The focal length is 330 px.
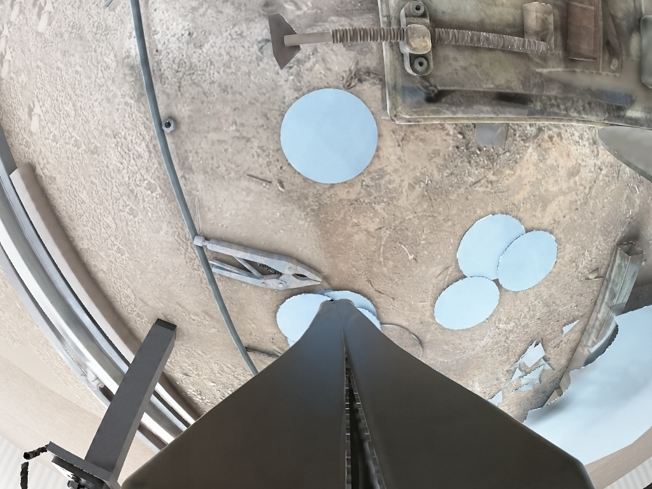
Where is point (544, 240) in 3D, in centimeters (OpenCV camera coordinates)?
(34.2, -0.5, 43.7)

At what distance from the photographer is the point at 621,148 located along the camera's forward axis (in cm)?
13.0

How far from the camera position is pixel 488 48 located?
0.849 feet

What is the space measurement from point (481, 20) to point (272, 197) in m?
0.325

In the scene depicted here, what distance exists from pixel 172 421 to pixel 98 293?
43.4cm

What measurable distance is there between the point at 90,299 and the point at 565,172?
817 mm

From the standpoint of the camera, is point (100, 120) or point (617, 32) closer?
point (617, 32)

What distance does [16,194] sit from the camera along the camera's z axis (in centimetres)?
38.9

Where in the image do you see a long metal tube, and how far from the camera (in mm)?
[99,304], 507 mm

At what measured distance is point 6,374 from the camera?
815mm

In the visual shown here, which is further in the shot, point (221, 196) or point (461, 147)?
point (221, 196)

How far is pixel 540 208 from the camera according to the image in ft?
1.356

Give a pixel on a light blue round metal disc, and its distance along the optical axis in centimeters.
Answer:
[338,138], 37.8 centimeters

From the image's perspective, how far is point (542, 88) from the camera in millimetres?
274

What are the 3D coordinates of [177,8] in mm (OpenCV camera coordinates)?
(-178, -284, 295)

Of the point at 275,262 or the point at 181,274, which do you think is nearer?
the point at 275,262

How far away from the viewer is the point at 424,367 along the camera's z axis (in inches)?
1.72

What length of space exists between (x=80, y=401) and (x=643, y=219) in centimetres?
156.7

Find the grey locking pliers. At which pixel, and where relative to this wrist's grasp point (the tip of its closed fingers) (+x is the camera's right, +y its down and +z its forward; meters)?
(288, 265), offset (-0.055, 0.009, 0.364)

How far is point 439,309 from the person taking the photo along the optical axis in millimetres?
508

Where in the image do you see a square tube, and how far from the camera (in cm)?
[610,306], 45.7 cm
